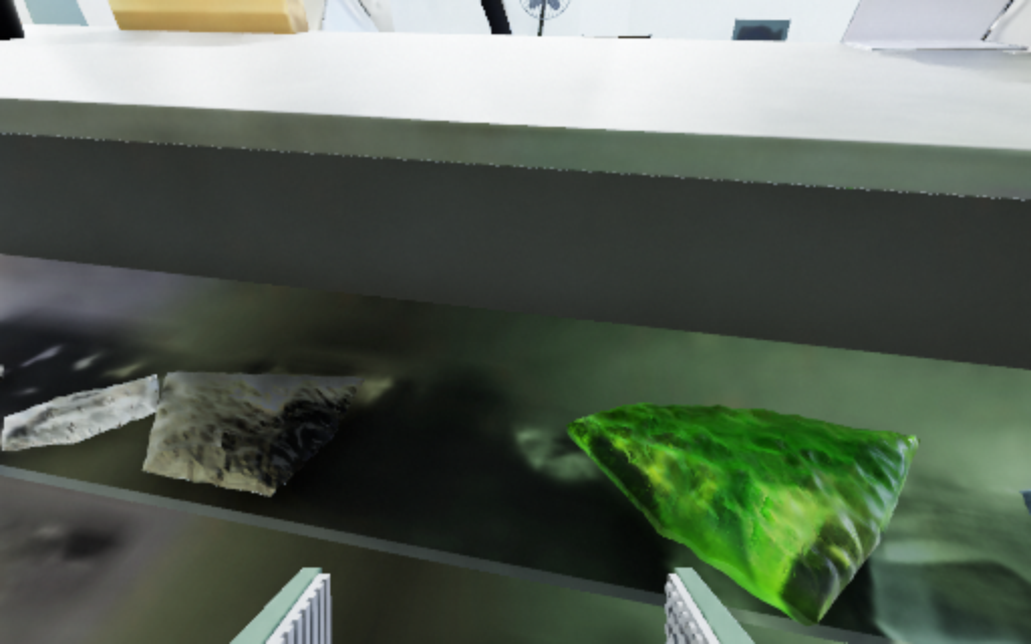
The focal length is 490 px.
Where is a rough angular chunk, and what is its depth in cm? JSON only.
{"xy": [202, 423], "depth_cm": 44.8}
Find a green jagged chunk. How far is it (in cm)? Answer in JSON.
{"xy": [766, 473], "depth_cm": 31.9}
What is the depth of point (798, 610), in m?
0.282
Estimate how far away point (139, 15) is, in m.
0.514
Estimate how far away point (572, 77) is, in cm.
29.0
